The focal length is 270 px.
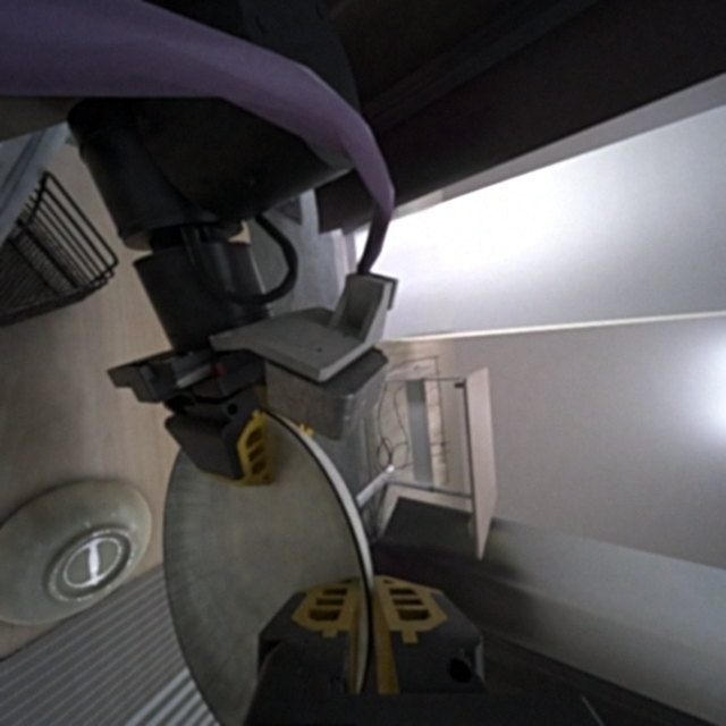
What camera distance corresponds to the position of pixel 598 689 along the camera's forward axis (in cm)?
83.9

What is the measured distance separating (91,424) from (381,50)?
4.426ft

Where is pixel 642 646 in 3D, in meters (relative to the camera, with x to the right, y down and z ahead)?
(1.018, 1.030, 0.981)

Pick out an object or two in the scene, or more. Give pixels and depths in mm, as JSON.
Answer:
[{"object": "black wire basket", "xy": [33, 306], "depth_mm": 196}, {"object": "round ceramic container", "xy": [66, 529], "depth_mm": 240}]

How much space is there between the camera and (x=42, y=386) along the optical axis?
268mm

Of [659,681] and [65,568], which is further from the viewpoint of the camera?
[659,681]

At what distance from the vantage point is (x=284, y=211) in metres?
1.345

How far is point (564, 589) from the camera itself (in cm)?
125.8

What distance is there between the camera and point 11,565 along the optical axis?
0.724 ft

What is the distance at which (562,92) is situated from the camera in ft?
2.574

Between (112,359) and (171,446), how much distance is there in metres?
0.129

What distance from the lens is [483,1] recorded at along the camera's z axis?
2.613ft

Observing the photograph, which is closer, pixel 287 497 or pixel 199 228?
pixel 199 228

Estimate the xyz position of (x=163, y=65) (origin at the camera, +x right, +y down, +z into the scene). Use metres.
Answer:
(-0.023, -0.034, 0.031)

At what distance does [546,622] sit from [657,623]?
42.4 centimetres

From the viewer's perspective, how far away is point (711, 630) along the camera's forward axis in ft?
3.378

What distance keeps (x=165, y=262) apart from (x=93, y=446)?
303 mm
